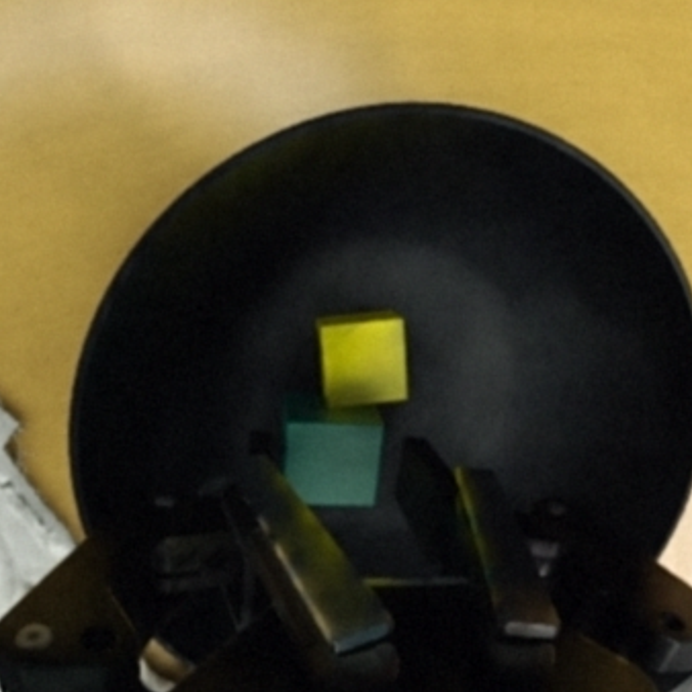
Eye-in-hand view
- how far away is pixel <44, 639> from the camera in this shot
(in centimetres)
- About 6.3 centimeters.
- Looking at this photo, is pixel <301, 602> farther from the camera than the green block at <312, 439>? Answer yes or no.
- No
- the depth at the yellow block at <357, 375>, in centimetres?
- Its depth is about 17.2 centimeters.
- distance the green block at <312, 439> and the yellow block at <357, 375>
(in centimetres)
- About 2.5 centimeters.
